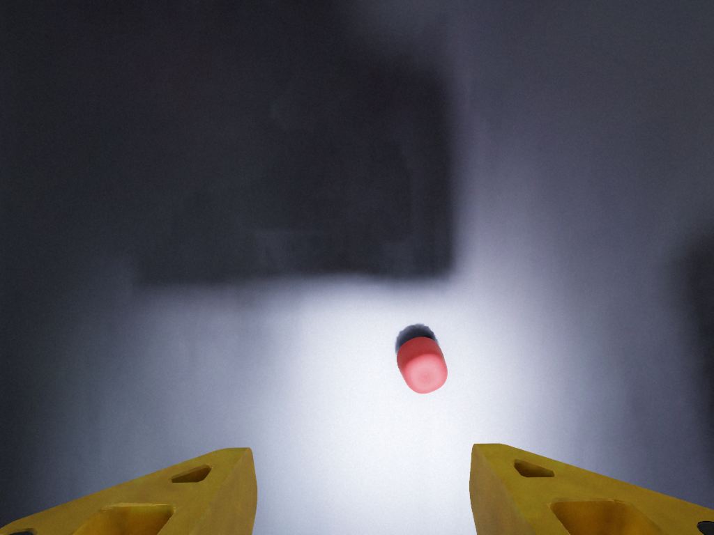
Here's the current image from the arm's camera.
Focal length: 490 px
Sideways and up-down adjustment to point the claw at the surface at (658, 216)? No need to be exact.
0.10 m to the right and 0.02 m up, then it's aligned.
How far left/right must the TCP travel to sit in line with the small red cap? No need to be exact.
That's 0.02 m to the right.
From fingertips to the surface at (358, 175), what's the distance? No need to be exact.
roughly 0.09 m
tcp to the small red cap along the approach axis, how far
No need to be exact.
0.06 m more.
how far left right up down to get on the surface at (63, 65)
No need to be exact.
The move is 0.09 m to the left and 0.07 m up.
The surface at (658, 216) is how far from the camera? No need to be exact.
0.16 m, roughly.
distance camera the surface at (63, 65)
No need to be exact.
I'd say 0.15 m.
